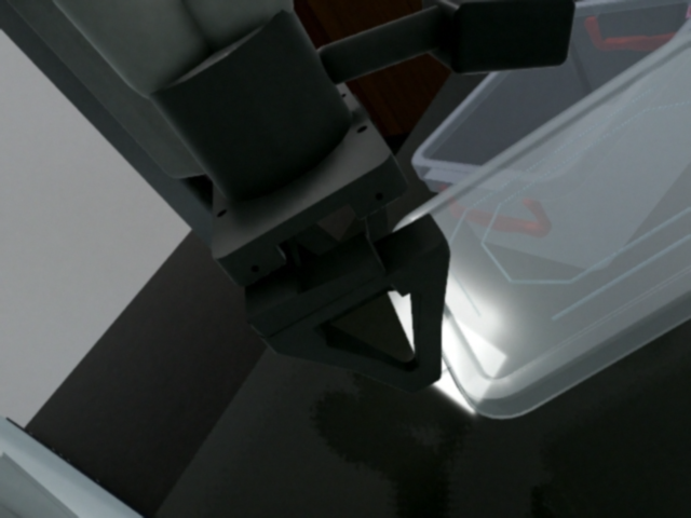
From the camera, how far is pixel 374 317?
1.572ft

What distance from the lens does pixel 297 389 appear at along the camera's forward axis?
0.470 m

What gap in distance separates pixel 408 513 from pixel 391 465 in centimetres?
3.5

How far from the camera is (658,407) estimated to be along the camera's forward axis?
0.304m

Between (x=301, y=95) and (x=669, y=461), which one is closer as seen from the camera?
(x=301, y=95)

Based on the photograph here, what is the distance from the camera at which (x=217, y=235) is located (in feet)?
0.651

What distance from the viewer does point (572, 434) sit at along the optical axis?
0.319 m

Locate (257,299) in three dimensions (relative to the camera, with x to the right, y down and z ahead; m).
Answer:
(-0.028, 0.013, 0.190)

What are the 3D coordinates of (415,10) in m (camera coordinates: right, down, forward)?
(0.236, -0.842, 2.026)

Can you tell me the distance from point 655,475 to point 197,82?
26.6cm

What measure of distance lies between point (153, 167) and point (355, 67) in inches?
27.47

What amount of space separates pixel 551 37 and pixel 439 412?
0.811 ft

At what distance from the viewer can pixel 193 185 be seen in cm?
84.5

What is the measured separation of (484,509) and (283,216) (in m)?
0.217

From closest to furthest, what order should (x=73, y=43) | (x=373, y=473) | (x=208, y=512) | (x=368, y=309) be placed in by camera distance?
(x=373, y=473), (x=208, y=512), (x=368, y=309), (x=73, y=43)

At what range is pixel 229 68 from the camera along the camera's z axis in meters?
0.178

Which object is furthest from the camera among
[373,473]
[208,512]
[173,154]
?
[173,154]

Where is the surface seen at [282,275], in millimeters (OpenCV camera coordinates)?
(-21, 5, 197)

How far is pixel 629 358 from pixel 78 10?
0.311 meters

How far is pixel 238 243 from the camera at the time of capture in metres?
0.187

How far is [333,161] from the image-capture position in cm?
19.7

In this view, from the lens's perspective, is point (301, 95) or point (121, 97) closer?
point (301, 95)

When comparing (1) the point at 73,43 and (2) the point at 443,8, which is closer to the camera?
(2) the point at 443,8
